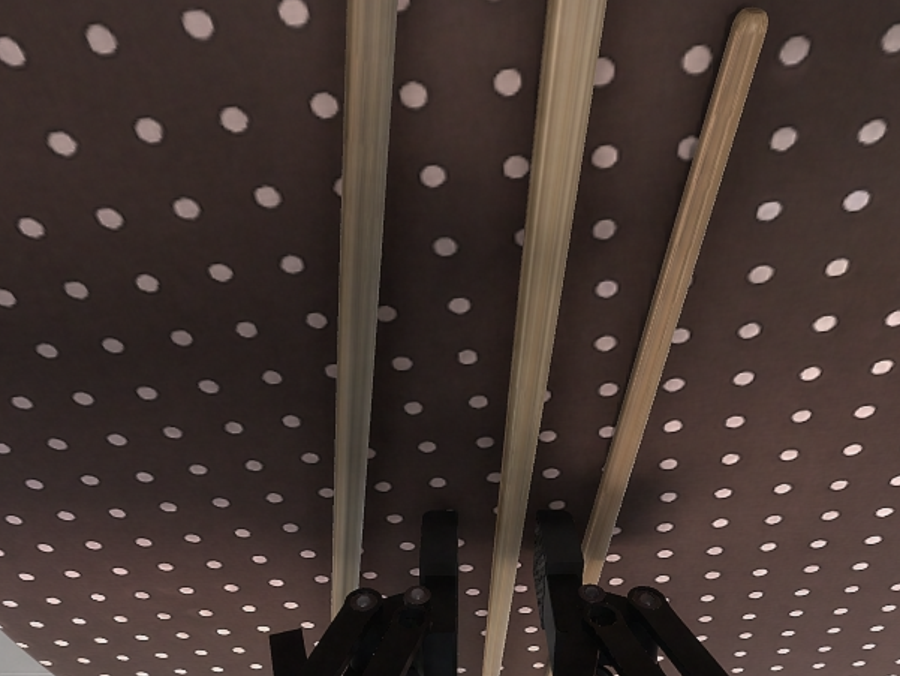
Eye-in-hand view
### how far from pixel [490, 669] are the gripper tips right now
That's about 67 mm.

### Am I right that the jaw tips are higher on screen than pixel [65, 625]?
Yes.

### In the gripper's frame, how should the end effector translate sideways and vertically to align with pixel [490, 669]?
Shift 1 mm to the right and 62 mm down.

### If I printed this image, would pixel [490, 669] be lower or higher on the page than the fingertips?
In the image, pixel [490, 669] appears lower than the fingertips.

